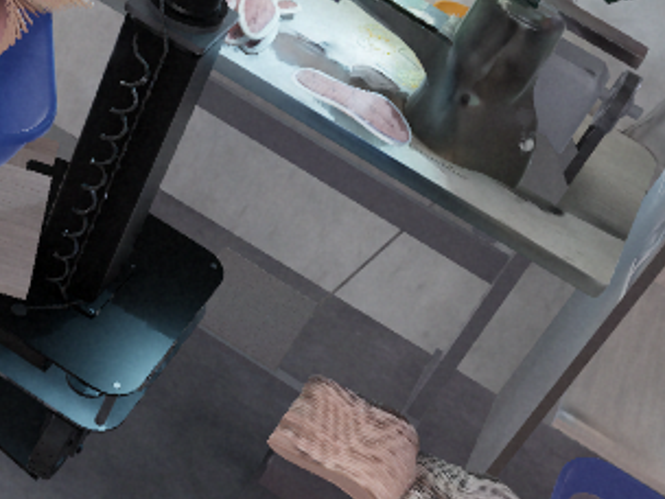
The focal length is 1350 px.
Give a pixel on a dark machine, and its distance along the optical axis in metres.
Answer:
(508, 79), 2.425 metres

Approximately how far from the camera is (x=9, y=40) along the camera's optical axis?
2.342 m

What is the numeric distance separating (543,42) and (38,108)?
88.3 cm

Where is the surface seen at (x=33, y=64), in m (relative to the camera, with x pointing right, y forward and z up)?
(-0.528, 2.341, 0.327)

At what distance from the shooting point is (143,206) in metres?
2.389

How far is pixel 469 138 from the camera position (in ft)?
8.221

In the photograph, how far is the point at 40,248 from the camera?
2437mm

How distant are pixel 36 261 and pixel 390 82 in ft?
2.524

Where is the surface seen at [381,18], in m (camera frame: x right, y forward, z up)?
(0.093, 2.532, 0.433)

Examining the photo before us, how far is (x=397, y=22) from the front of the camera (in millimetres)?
2522

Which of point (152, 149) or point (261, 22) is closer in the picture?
point (152, 149)

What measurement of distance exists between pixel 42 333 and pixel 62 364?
73 millimetres

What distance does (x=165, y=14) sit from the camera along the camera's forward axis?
208.3 centimetres

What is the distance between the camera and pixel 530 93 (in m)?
2.478

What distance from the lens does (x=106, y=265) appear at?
7.896ft

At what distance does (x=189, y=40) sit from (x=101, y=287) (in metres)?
0.587

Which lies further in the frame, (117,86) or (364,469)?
(364,469)
